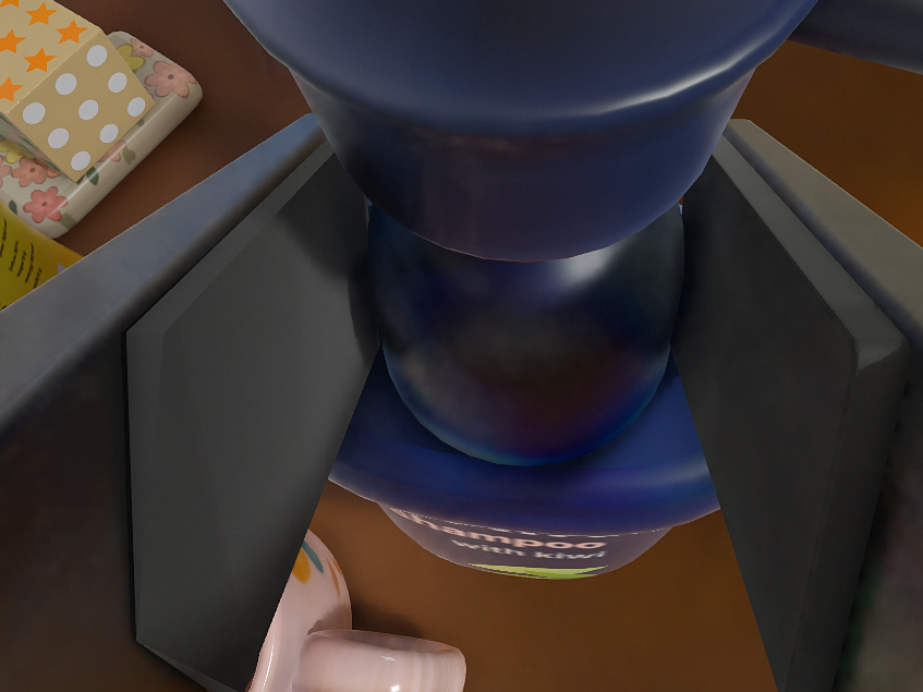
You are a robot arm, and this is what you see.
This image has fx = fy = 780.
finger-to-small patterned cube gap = 33.4 centimeters.
